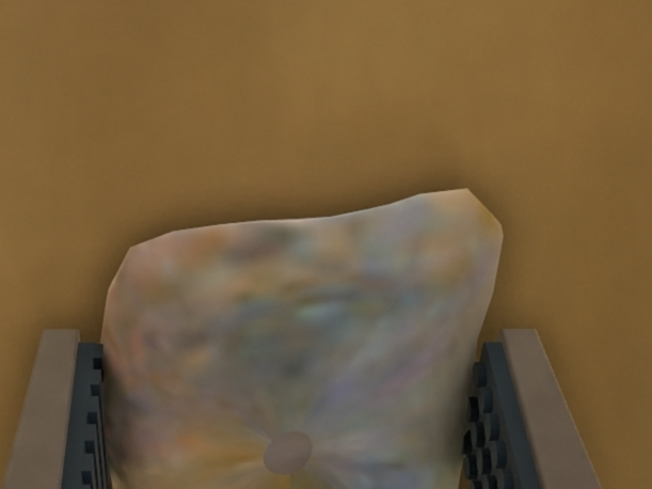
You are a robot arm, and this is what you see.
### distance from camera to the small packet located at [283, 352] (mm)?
Approx. 132 mm.

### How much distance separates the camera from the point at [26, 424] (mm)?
Approx. 126 mm.

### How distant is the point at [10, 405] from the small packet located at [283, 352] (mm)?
Approx. 47 mm.

